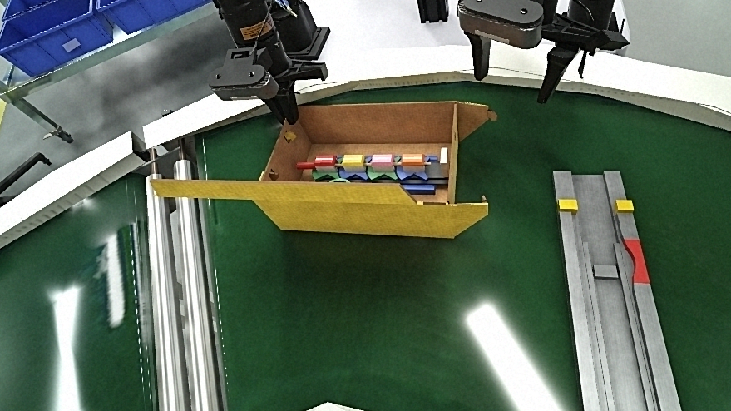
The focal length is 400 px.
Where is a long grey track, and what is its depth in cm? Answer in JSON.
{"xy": [586, 207], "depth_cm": 52.4}
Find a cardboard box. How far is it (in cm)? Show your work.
Pixel: (417, 126)
Edge pixels: (319, 231), (326, 104)
Size in pixels = √((326 − 319)² + (231 − 104)²) = 127 px
True size ≈ 19.1 cm
Distance from the camera = focal length × true size ÷ size in pixels = 400 × 19.1 ÷ 127 = 60.2 cm
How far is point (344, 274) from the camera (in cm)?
54.2
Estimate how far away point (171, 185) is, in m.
0.350
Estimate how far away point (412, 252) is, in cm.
54.1
